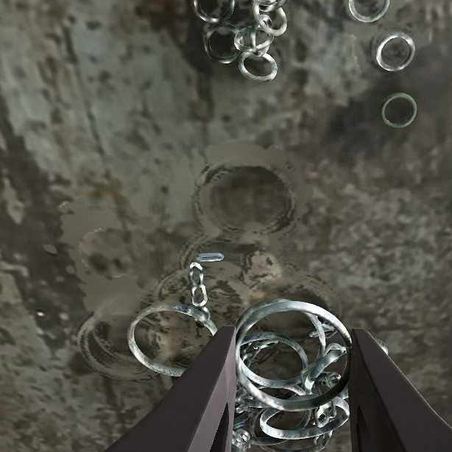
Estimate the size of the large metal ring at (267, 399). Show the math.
Real span ~ 2.6 cm
Edge pixels: (237, 333), (349, 379)
Span in pixels = sqrt((349 - 237)**2 + (379 - 333)**2) = 121 px
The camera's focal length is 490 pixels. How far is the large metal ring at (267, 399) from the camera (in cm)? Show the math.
Depth = focal length * real span / span in pixels = 490 * 2.6 / 121 = 10.5 cm
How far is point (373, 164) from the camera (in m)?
0.119
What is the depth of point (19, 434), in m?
0.164
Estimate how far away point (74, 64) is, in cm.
10.8
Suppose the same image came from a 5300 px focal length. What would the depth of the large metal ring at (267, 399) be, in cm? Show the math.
Depth = focal length * real span / span in pixels = 5300 * 2.6 / 121 = 113.9 cm
